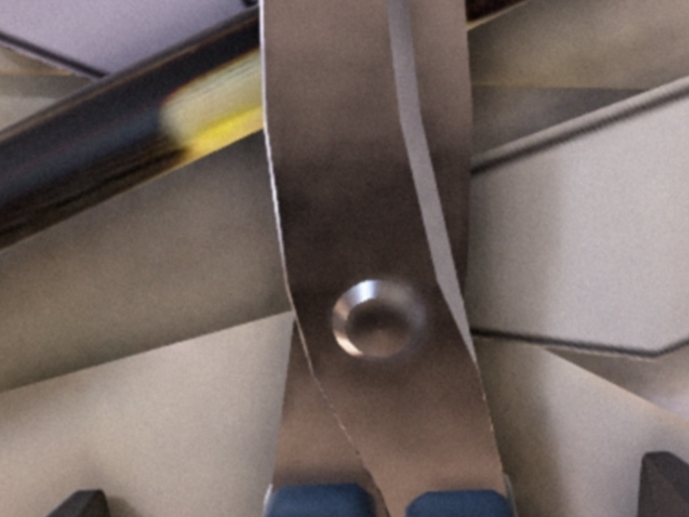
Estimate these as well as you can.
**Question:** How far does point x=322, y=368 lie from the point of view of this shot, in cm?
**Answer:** around 8.8 cm

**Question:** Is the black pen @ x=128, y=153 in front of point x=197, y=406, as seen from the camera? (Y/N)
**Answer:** Y

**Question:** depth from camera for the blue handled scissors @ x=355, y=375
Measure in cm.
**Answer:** around 8.8 cm

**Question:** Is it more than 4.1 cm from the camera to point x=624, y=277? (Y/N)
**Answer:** Y

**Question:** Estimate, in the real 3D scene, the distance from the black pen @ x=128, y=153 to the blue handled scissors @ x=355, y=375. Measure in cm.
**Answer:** around 2.8 cm

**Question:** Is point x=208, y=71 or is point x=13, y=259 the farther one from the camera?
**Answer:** point x=13, y=259

